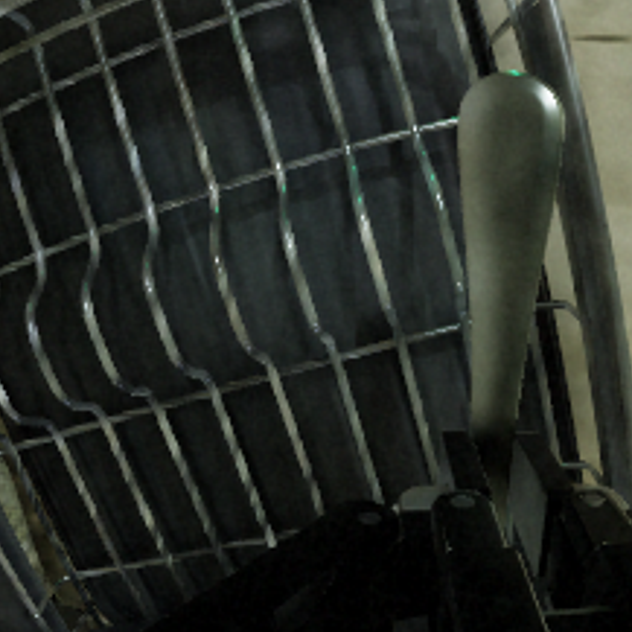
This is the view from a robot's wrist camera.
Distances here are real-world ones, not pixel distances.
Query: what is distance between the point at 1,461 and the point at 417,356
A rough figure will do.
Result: 27cm
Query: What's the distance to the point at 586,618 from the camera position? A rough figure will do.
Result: 9cm
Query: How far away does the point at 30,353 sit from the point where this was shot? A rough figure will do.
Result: 35cm
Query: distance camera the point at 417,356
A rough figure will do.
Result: 33cm
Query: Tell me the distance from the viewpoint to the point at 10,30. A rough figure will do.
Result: 31cm
